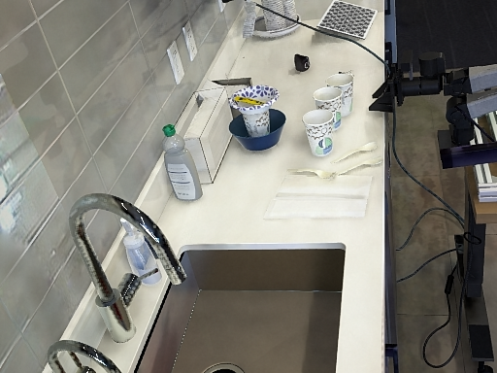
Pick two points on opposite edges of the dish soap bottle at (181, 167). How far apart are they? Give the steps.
True size ≈ 8.3 cm
Opposite edges: (167, 172), (195, 163)
Size in pixels = √((195 - 167)² + (172 - 163)²) = 29 px
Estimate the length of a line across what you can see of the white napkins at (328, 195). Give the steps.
True size ≈ 24.8 cm
Opposite edges: (273, 197), (368, 195)
Size in pixels = √((368 - 273)² + (197 - 195)²) = 95 px
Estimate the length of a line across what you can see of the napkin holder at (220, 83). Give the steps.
True size ≈ 13.3 cm
Opposite edges: (213, 82), (252, 82)
Size in pixels = 252 - 213 = 39 px
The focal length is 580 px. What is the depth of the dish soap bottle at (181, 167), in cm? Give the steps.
Depth = focal length × true size / size in pixels = 580 × 8.3 / 29 = 166.0 cm
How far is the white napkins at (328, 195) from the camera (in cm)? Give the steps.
Depth = focal length × true size / size in pixels = 580 × 24.8 / 95 = 151.4 cm
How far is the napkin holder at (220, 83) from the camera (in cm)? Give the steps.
Depth = focal length × true size / size in pixels = 580 × 13.3 / 39 = 197.8 cm
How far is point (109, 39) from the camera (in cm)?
135.1
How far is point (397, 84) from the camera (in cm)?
168.3
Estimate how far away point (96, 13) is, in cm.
129.8
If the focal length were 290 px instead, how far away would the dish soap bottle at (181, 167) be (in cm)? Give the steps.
Depth = focal length × true size / size in pixels = 290 × 8.3 / 29 = 83.0 cm
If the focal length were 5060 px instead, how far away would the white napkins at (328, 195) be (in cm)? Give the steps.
Depth = focal length × true size / size in pixels = 5060 × 24.8 / 95 = 1320.9 cm
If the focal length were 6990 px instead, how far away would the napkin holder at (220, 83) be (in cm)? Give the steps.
Depth = focal length × true size / size in pixels = 6990 × 13.3 / 39 = 2383.8 cm
